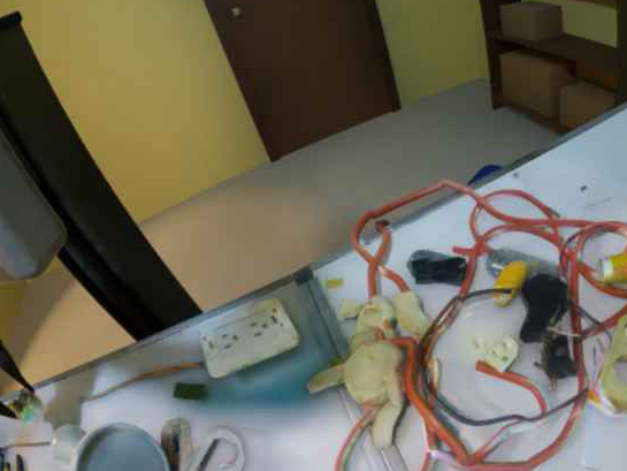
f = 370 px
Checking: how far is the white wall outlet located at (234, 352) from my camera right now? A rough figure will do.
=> 40 centimeters.
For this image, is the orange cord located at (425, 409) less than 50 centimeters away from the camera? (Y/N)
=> Y.
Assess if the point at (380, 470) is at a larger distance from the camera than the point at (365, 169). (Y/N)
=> N.
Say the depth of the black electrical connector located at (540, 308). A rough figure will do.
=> 31 centimeters.
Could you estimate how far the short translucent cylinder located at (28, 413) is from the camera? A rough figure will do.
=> 33 centimeters.
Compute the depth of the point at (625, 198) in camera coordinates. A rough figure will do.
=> 38 centimeters.
